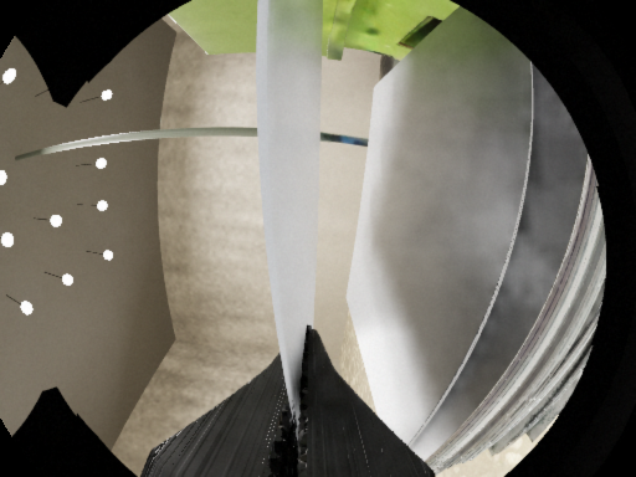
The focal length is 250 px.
Tell me the distance from the viewpoint to the grey metal sheet located at [265, 106]. Tell me briefly.
I'd say 19 mm.

Tell me the distance from the viewpoint to pixel [544, 191]. Tell me briefly.
I'd say 77 mm.

Tell me the distance from the viewpoint to pixel [493, 196]. Tell me briefly.
I'd say 106 mm.

Tell me the distance from the viewpoint to pixel [398, 307]. Tell me briefly.
I'd say 221 mm.

Tell me the distance from the viewpoint to pixel [555, 383]. Tell me briefly.
I'd say 114 mm.

Tell me the distance from the viewpoint to pixel [521, 261]. Tell me briefly.
I'd say 91 mm.

What depth does the camera see pixel [589, 301] at? Tell me briefly.
I'd estimate 84 mm.

